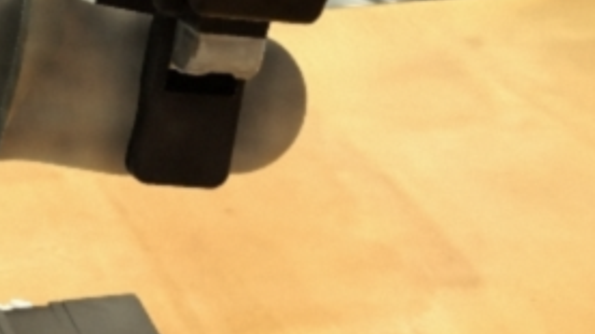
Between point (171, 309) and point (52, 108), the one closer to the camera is point (52, 108).
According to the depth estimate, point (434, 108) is 150 cm from the camera.
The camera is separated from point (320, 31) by 158 cm.
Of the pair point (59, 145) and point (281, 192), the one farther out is point (281, 192).
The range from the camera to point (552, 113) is 150 cm.
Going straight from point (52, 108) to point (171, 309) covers 42 cm.
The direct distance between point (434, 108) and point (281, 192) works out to 9 cm.
